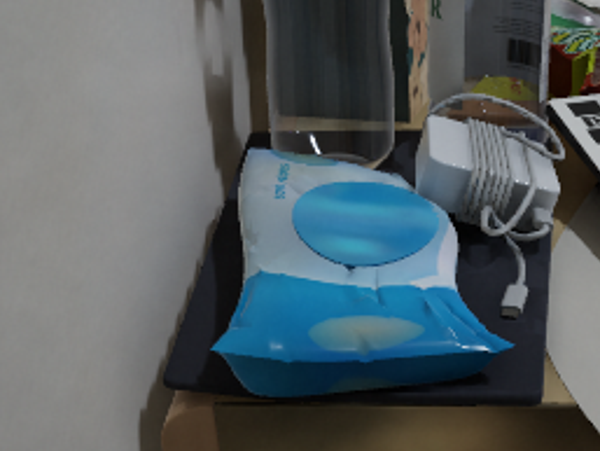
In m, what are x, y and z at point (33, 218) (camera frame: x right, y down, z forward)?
(-0.091, -0.002, 0.353)

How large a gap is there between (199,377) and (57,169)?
0.423 ft

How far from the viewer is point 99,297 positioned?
1.382ft

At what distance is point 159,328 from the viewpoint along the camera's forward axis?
0.517m

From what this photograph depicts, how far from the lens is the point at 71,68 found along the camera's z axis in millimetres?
396

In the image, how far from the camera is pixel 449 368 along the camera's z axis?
434mm

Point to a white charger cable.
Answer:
(470, 164)

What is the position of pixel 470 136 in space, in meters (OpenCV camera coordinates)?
(0.102, -0.052, 0.597)

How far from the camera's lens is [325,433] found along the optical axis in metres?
0.448

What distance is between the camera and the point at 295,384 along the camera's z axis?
43.1 cm

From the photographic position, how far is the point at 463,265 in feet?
1.783

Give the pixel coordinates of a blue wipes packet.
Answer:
(337, 248)

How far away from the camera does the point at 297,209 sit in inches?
21.18

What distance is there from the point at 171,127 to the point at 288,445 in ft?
0.631
